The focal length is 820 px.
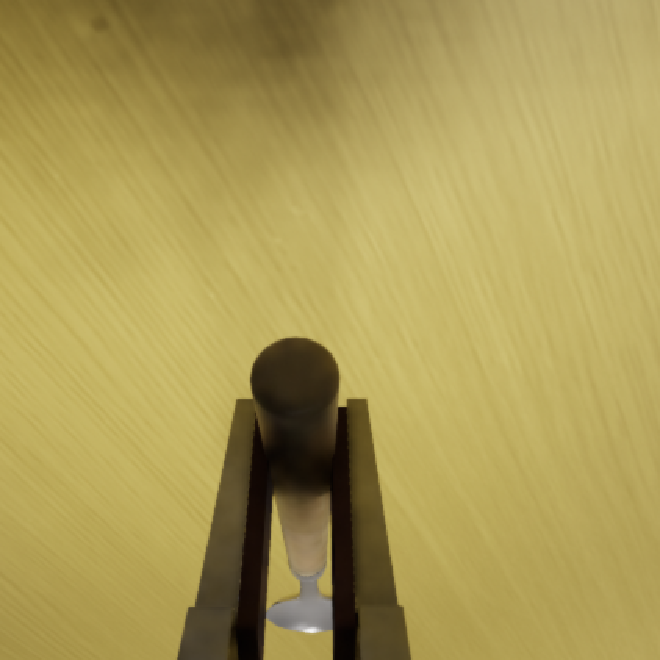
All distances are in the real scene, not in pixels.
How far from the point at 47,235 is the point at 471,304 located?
0.130 metres

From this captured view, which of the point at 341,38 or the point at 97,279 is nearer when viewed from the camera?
the point at 341,38

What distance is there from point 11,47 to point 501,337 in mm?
164

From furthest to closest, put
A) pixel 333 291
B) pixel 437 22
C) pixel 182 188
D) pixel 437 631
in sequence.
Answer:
pixel 437 631 → pixel 333 291 → pixel 182 188 → pixel 437 22

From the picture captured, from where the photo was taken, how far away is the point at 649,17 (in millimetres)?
189

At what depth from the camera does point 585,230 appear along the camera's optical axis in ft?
0.759

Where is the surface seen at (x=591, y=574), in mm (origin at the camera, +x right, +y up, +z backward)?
(112, -104, -356)

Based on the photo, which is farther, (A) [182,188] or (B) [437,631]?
(B) [437,631]

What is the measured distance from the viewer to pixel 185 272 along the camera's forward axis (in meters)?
0.248

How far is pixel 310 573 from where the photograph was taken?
0.199 metres

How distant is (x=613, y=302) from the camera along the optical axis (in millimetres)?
250

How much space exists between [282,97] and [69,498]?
203mm

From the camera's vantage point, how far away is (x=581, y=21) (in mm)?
190

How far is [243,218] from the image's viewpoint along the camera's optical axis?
23.3cm

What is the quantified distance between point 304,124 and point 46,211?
8.1 cm

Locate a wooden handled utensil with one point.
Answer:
[285,379]

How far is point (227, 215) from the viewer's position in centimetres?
23.3

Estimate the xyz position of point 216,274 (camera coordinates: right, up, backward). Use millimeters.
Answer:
(-35, 17, -248)
